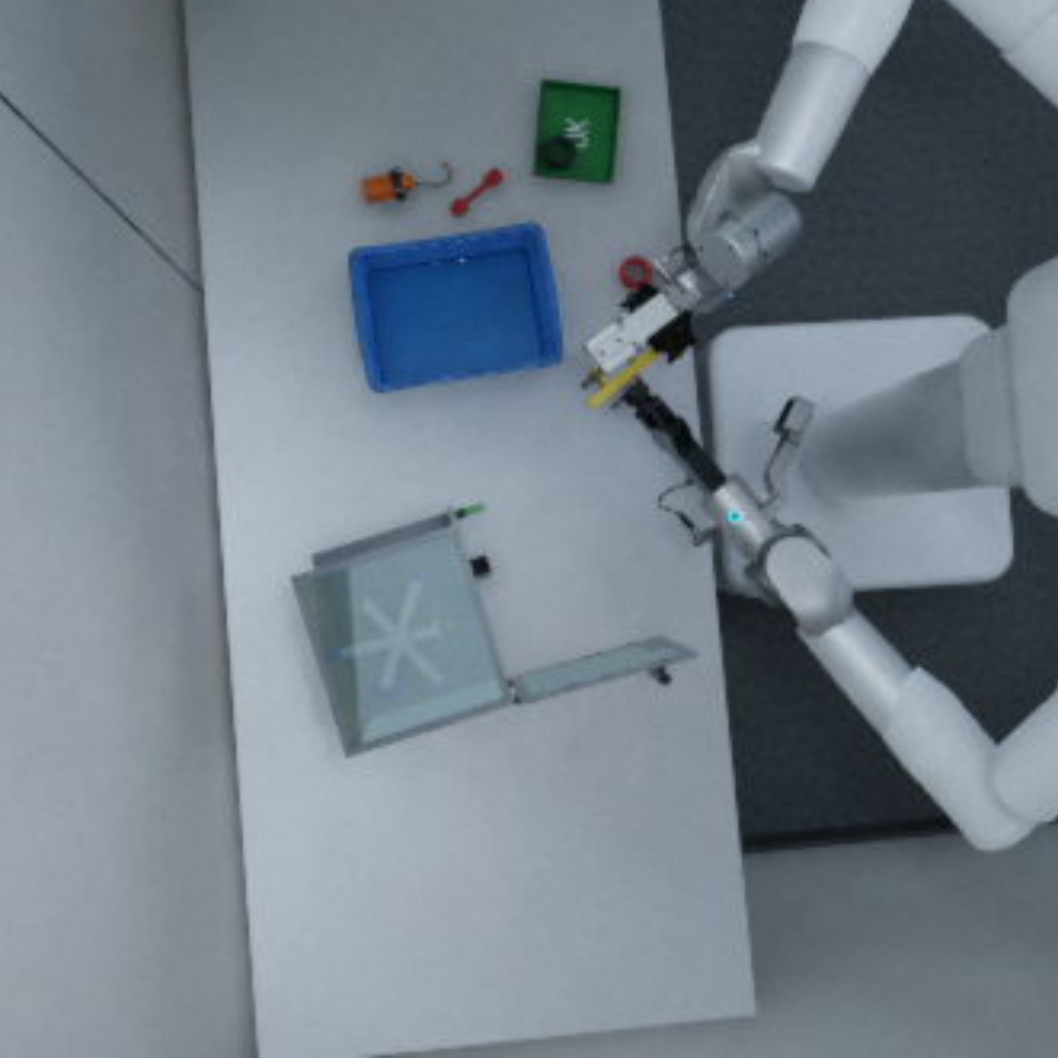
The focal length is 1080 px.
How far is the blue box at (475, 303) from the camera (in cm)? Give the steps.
Real size ≈ 24.8 cm
Edges: (355, 322), (555, 292)
Size in pixels = sqrt((555 - 355)^2 + (322 - 292)^2) = 202 px
Distance = focal length * real size / size in pixels = 1080 * 24.8 / 202 = 132.6 cm
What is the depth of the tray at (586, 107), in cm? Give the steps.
Real size ≈ 12.9 cm
Edges: (572, 180), (581, 83)
Size in pixels = sqrt((581 - 572)^2 + (180 - 83)^2) = 97 px
Distance = focal length * real size / size in pixels = 1080 * 12.9 / 97 = 143.6 cm
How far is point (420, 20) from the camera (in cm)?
140.6
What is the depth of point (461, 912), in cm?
134.1
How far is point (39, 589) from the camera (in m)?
0.77
